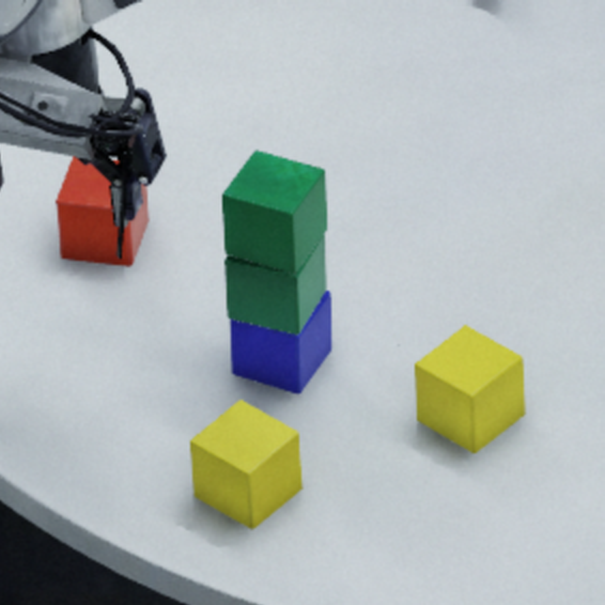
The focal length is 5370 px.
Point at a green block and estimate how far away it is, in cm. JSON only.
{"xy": [266, 300], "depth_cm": 340.2}
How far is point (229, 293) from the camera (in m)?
3.41
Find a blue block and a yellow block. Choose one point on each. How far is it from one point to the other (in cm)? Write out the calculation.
Blue block: pixel (253, 362), depth ≈ 344.7 cm
Yellow block: pixel (484, 377), depth ≈ 336.7 cm
Difference across the image ≈ 13.8 cm
Depth difference = 344.7 - 336.7 = 8.0 cm
Distance = √(difference across the image² + depth difference²) = √(13.8² + 8.0²) = 16.0 cm
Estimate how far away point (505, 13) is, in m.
3.71
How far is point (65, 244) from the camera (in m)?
3.56
